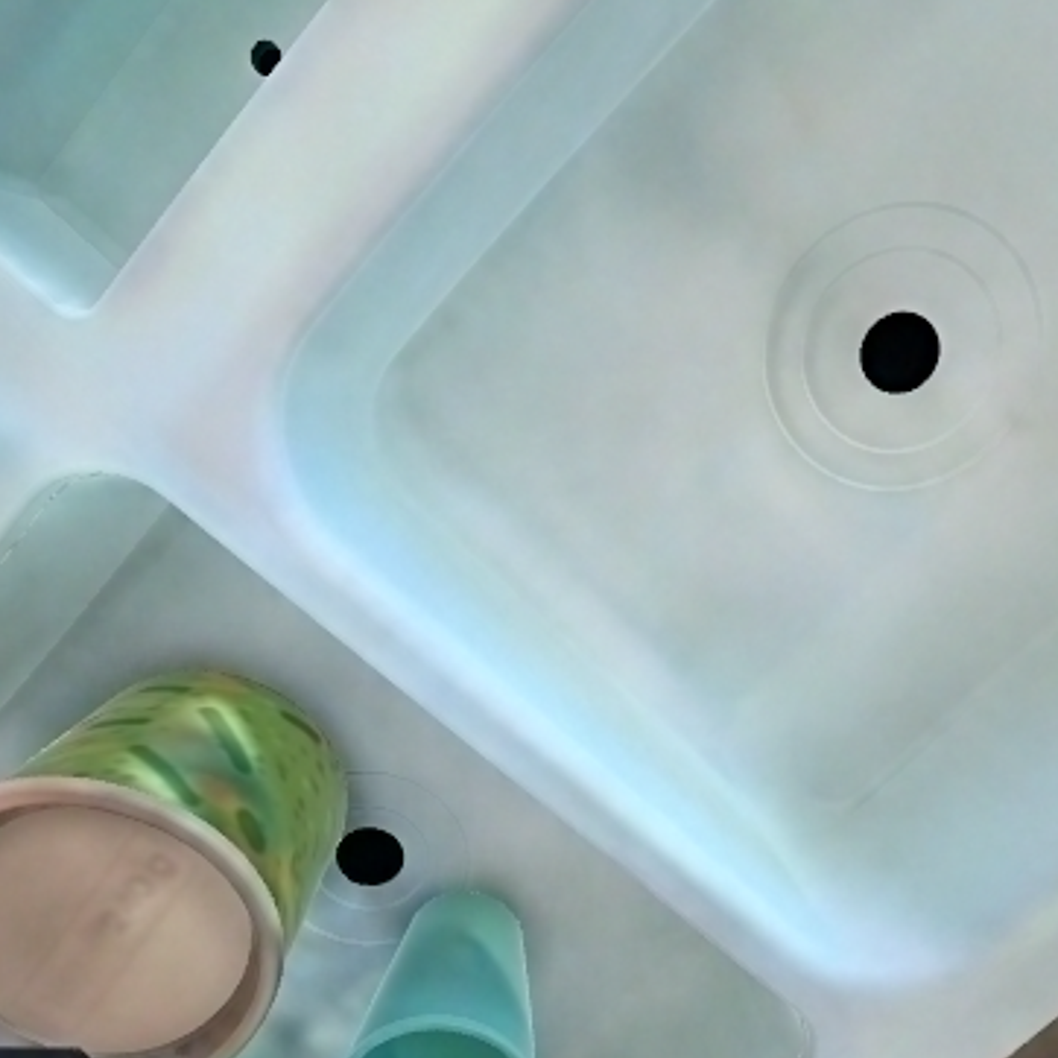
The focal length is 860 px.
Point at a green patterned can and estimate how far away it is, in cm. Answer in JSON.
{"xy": [200, 746], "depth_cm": 16.3}
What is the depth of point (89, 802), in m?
0.138
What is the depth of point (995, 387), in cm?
19.7
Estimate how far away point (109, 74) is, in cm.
14.6
